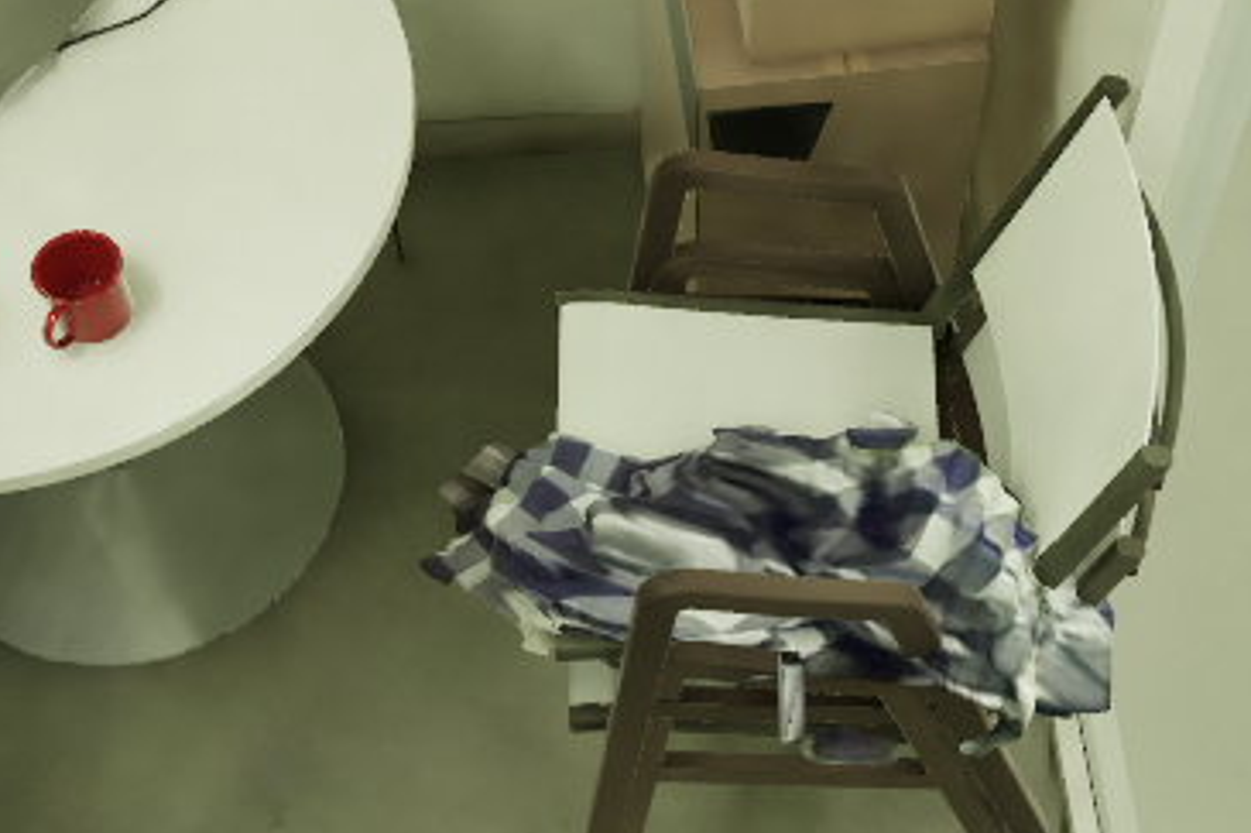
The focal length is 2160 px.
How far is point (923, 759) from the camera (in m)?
2.285
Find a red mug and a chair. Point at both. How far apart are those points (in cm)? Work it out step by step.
Red mug: at (94, 258), depth ≈ 220.5 cm
Chair: at (683, 375), depth ≈ 236.2 cm
Offset in the image plane ≈ 61.7 cm
Depth offset = 236.2 − 220.5 = 15.7 cm
Straight-line distance = √(offset in the image plane² + depth offset²) = √(61.7² + 15.7²) = 63.7 cm
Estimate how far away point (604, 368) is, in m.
2.354
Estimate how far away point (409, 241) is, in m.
3.195
